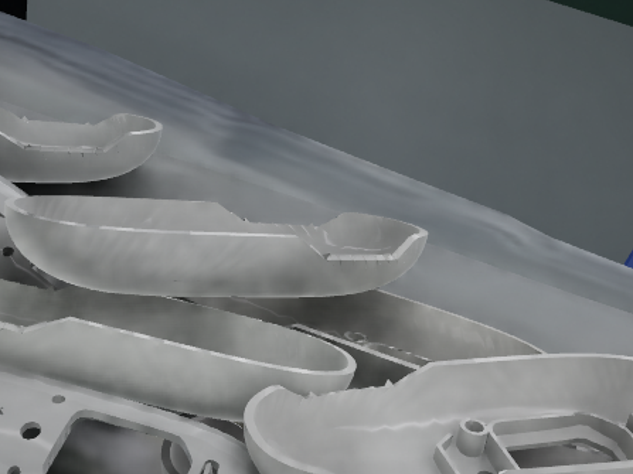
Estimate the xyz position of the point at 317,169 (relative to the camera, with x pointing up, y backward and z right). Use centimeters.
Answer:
(1.9, -43.9, 0.0)

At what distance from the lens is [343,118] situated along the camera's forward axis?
2.158m

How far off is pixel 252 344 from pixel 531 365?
0.058 meters

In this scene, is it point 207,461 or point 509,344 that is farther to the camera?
point 509,344

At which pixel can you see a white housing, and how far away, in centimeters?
[150,246], 30.3 centimeters

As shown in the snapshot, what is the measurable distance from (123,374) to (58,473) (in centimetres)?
3.3

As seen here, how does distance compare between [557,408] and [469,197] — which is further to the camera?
[469,197]

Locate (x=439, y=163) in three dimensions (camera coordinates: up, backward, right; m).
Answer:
(0.100, -2.084, 0.166)

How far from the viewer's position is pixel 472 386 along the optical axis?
310mm

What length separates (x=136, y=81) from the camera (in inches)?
18.48

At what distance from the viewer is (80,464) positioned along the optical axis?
1.036 ft

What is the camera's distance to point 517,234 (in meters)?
0.423

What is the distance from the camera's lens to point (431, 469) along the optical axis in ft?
0.981

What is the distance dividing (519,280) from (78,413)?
153mm

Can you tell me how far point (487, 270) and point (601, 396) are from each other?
87 mm

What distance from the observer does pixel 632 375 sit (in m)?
0.320

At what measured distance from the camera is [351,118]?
216.2 cm

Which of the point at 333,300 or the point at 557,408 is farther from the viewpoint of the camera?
the point at 333,300
